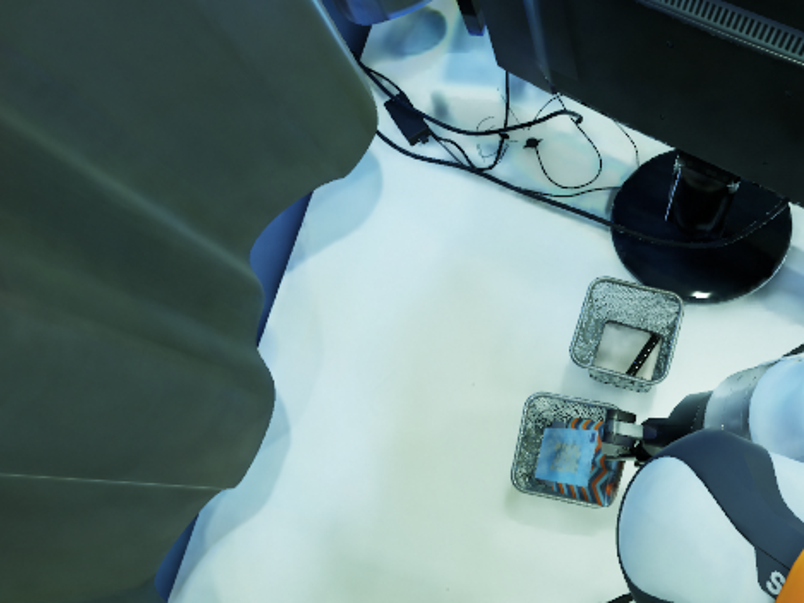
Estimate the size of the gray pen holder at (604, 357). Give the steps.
Real size ≈ 9.8 cm
Edges: (577, 320), (675, 347)
Size in the image = √((675 − 577)² + (347 − 320)²) = 102 px
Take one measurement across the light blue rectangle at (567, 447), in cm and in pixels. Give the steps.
Real size ≈ 5.5 cm
Edges: (560, 482), (571, 428)
Size in the image = √((571 − 560)² + (482 − 428)²) = 55 px
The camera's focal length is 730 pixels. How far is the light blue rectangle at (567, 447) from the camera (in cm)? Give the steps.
Distance = focal length × real size ÷ size in the image = 730 × 5.5 ÷ 55 = 73.0 cm
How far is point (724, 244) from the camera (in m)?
0.79
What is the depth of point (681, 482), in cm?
32.5
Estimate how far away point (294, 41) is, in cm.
62.4
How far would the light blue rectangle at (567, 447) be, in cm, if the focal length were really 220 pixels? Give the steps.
Distance = focal length × real size ÷ size in the image = 220 × 5.5 ÷ 55 = 22.0 cm
